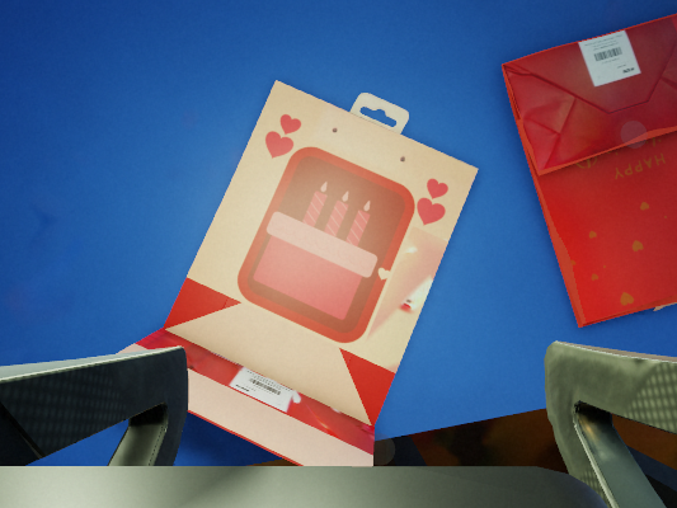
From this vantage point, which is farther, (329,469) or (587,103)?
(587,103)

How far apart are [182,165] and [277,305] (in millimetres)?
146

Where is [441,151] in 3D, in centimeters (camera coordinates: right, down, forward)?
(8.9, -8.9, 44.4)

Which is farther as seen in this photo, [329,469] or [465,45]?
[465,45]

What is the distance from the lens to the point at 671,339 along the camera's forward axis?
0.43 m

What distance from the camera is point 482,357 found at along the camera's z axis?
0.43 meters

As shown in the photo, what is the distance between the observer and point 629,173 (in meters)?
0.44

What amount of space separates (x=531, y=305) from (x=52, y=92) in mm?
452

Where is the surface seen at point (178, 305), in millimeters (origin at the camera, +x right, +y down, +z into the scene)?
(-135, 43, 428)

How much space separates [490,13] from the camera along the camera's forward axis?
17.90 inches

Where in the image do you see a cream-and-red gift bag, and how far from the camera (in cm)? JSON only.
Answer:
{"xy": [258, 325], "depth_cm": 42.8}

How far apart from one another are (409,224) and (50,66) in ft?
1.12

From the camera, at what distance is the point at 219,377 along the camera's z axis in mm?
383

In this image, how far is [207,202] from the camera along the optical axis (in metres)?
0.44

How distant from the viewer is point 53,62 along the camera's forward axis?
1.456 ft

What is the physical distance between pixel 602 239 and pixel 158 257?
377 millimetres

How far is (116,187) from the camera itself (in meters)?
0.44

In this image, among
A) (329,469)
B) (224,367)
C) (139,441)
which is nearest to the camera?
(329,469)
